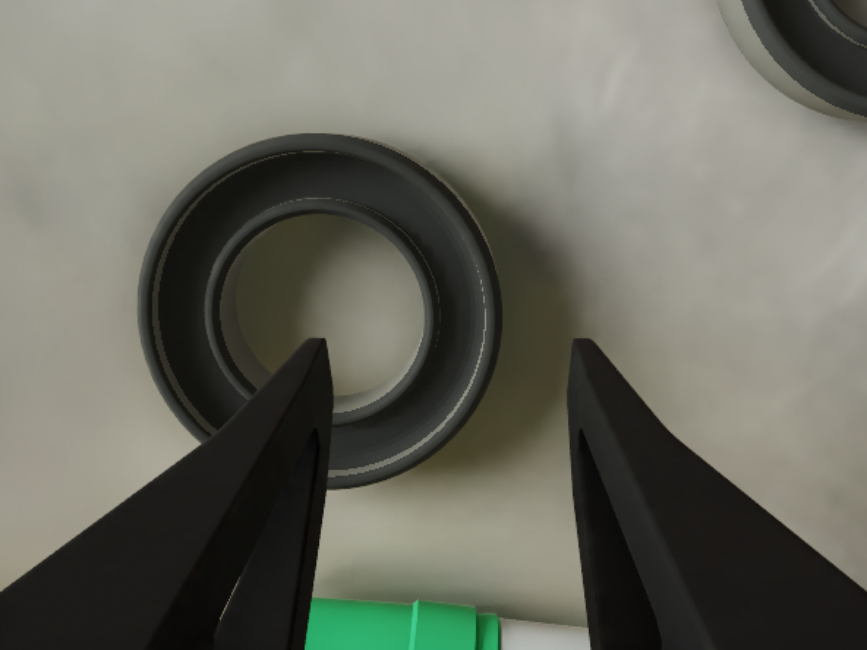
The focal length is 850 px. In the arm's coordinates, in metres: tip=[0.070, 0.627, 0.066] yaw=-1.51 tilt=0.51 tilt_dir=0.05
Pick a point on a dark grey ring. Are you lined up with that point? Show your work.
Dark grey ring: pixel (211, 360)
Going straight down, the gripper lands at: (453, 319)
Offset right in the image ≈ -0.052 m
Offset up in the image ≈ -0.008 m
Image right, in the arm's axes = (cos(yaw), sin(yaw)) = (cos(-1.51), sin(-1.51)) = (0.061, -0.998)
Image up, in the arm's axes = (-sin(yaw), cos(yaw)) = (0.998, 0.061)
Move = offset right × image right + offset up × image up = -0.052 × (0.061, -0.998) + (-0.008) × (0.998, 0.061) = (-0.011, 0.051) m
Goal = tip + move = (0.070, 0.627) + (-0.011, 0.051) = (0.059, 0.678) m
Length of the move = √((-0.011)² + 0.051²) = 0.052 m
Lined up (within 0.02 m)? 0.052 ≥ 0.02, so no
